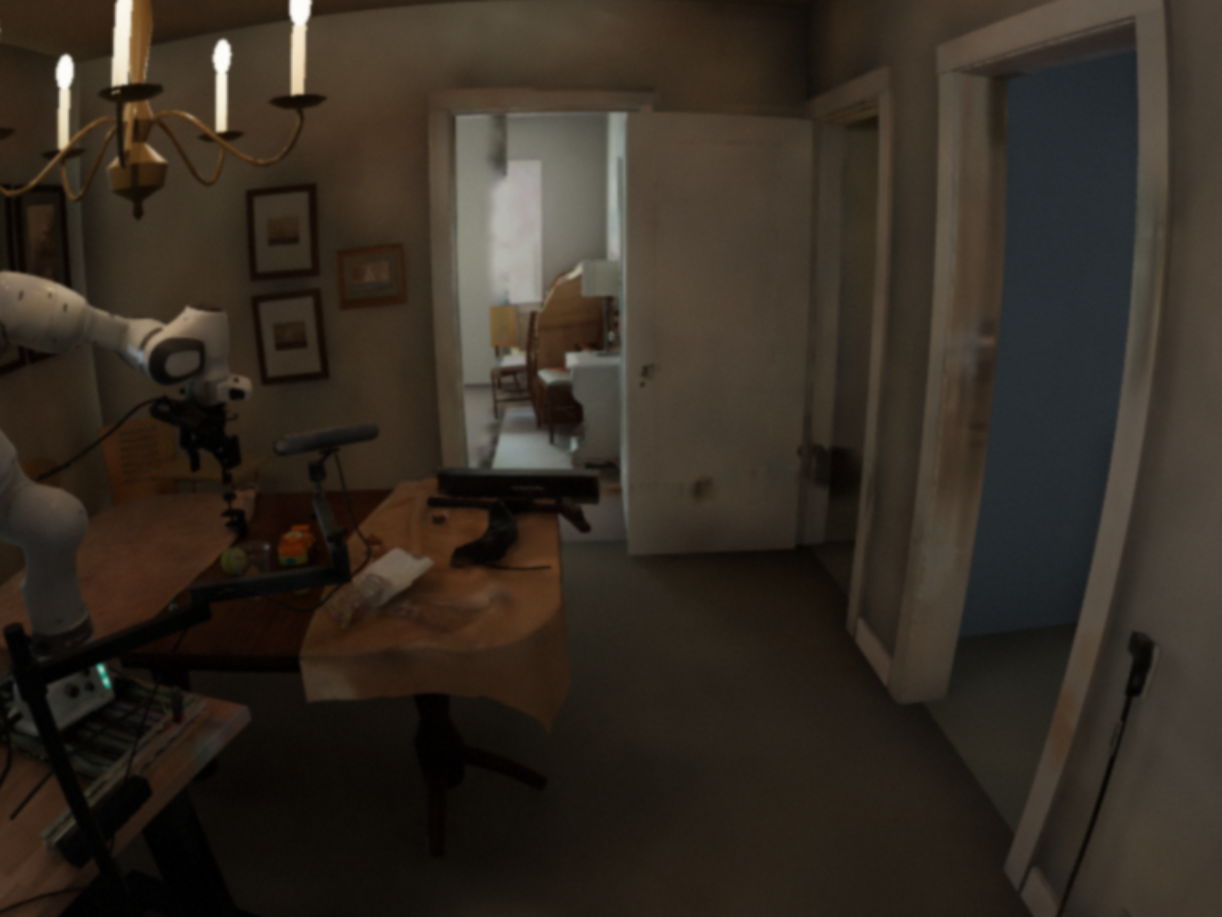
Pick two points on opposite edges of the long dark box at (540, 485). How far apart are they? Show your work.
True span ≈ 46.0 cm
Edge pixels: (438, 484), (599, 486)
Span in the image = √((599 - 438)² + (486 - 484)²) = 161 px
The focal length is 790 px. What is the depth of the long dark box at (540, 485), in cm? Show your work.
Distance from the camera = focal length · true span / span in the image = 790 · 46.0 / 161 = 225.7 cm
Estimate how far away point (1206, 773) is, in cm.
107.1
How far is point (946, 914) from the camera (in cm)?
159.7
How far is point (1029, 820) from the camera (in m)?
1.623
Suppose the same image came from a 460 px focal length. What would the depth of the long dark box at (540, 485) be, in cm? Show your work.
Distance from the camera = focal length · true span / span in the image = 460 · 46.0 / 161 = 131.4 cm
